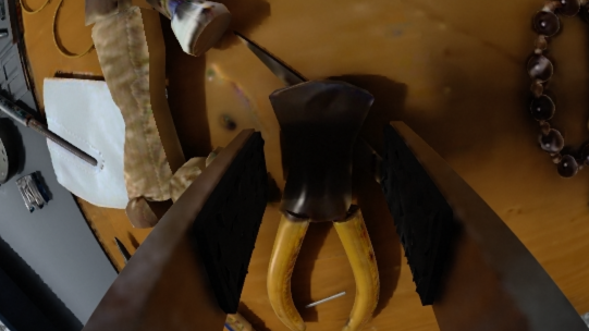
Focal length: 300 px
**What is the remaining forward travel for the fingers to reach pixel [14, 218]?**
1.0 cm

**What movement along the gripper's own three axes takes its tips to pixel [32, 162]?**
left 14.5 cm, up 0.7 cm, forward 1.0 cm

**how far till the fingertips are even with pixel [44, 80]**
0.8 cm

**does the gripper need to shift right to line up with pixel [44, 80]
(Y/N)**
N

**How far do I need to slide sideways to line up with pixel [14, 218]?**
left 19.0 cm

